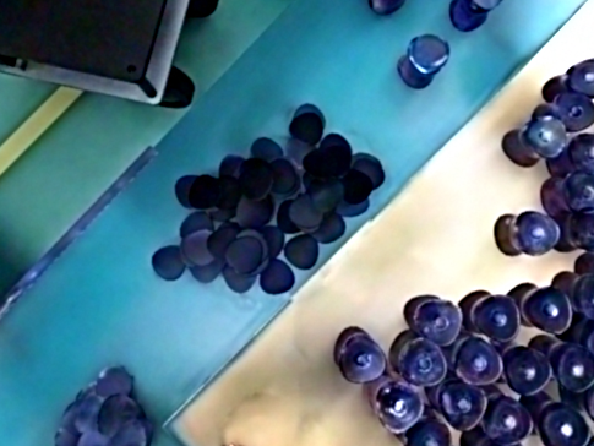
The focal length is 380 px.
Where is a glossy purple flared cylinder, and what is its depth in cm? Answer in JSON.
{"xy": [360, 359], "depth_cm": 18.6}
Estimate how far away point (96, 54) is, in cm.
59.5
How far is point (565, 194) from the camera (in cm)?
19.8
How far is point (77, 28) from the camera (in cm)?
60.1
